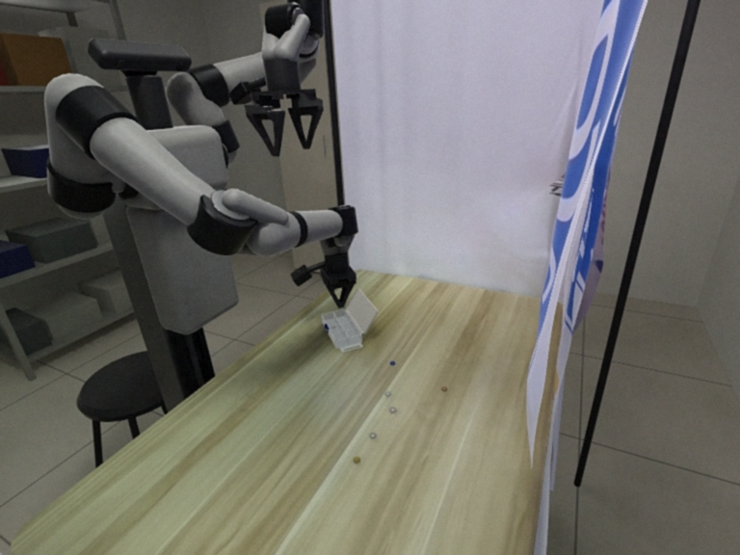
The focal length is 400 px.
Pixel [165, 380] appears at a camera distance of 1.04 m.
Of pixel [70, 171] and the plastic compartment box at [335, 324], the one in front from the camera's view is pixel [70, 171].
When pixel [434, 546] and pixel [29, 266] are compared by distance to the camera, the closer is pixel [434, 546].
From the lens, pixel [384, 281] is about 1.22 m away.
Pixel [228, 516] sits 0.55 m from the camera.
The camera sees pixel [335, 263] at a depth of 0.92 m.
